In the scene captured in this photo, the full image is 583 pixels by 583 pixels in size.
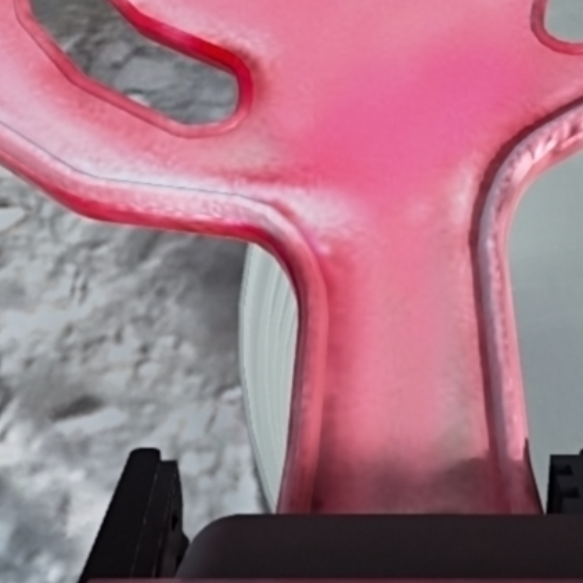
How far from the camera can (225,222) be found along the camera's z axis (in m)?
0.148

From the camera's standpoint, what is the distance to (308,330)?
0.139 meters

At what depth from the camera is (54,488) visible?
0.332m

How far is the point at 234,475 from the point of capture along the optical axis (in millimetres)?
330

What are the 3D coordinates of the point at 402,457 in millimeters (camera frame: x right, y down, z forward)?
(14, 20, 136)

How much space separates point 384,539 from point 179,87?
0.340 metres

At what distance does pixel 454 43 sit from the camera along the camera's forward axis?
0.514ft

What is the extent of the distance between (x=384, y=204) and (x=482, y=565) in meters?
0.100

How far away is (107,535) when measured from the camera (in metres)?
0.121

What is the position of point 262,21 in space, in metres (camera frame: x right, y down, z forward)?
(-0.004, -0.040, 0.159)

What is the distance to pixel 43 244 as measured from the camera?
36.3 cm

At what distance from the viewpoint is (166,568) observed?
12.5 cm

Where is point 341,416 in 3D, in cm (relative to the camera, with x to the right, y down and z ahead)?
(0.6, 1.5, 13.8)

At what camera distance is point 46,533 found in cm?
32.5
